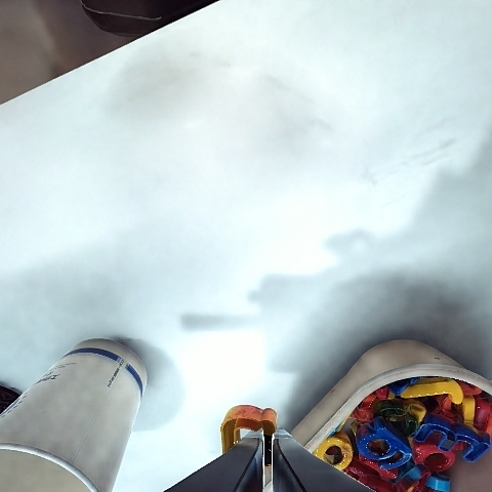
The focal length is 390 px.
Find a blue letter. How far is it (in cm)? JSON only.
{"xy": [448, 431], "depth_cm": 21.6}
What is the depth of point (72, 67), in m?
0.877
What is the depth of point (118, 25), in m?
0.738
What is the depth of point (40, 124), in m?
0.190
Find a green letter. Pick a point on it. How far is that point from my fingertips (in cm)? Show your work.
Where the fingertips would meet: pixel (267, 437), depth ≈ 15.4 cm
Green letter: pixel (391, 406), depth ≈ 20.6 cm
Ahead = object depth − fingertip depth = 20.6 − 15.4 = 5.2 cm
Right of the fingertips ≈ 6.6 cm
Down from the fingertips ≈ 0.9 cm
Total distance = √(ahead² + right² + down²) = √(5.2² + 6.6² + 0.9²) = 8.5 cm
